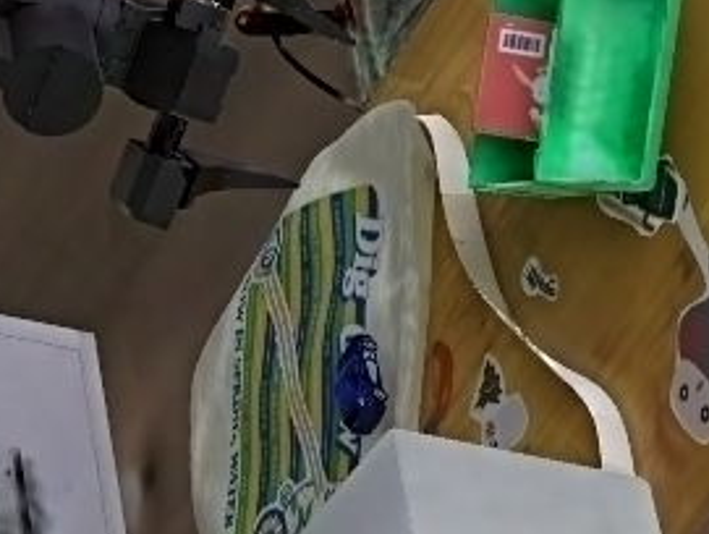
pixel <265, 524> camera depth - 11.0 ft
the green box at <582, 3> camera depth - 10.0 ft
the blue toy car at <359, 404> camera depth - 10.6 ft
